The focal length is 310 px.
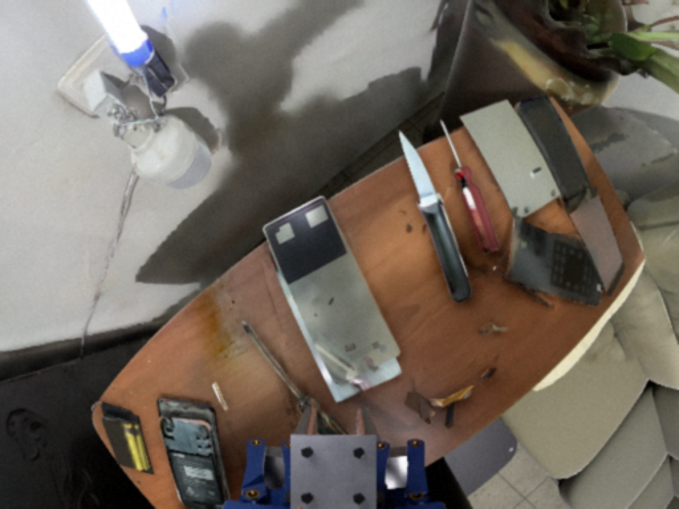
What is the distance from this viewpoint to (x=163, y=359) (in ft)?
0.865

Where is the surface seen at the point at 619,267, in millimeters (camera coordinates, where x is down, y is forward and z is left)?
(15, 263, -343)

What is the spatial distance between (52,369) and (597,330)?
3.433 feet

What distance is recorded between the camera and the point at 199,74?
289 millimetres

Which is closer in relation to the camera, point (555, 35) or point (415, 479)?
point (415, 479)

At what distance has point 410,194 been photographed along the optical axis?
10.73 inches

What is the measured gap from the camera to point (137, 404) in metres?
0.260

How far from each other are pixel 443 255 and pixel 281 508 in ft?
0.742

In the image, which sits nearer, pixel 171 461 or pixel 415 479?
pixel 415 479

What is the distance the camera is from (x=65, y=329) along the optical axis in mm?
435

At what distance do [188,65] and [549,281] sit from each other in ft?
1.471

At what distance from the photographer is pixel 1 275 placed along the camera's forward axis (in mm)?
221

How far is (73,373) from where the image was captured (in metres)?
0.419

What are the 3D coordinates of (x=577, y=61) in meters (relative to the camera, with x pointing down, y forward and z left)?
(-0.316, 0.322, -0.389)

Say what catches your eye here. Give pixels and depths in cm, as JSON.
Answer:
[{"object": "tube light", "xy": [133, 52], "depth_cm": 15.3}, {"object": "pinkish-grey screen panel", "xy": [604, 259], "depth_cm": 26.2}, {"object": "dark grey phone back cover", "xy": [544, 261], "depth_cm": 26.3}, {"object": "flat grey plate", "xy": [501, 155], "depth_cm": 27.0}, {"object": "dark grey rectangular slab", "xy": [528, 110], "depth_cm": 27.4}, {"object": "black phone", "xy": [198, 468], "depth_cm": 24.5}]

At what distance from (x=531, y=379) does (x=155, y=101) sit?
50.9 cm

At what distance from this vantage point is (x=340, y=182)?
104.5cm

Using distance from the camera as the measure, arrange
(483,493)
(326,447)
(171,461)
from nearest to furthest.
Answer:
1. (326,447)
2. (171,461)
3. (483,493)
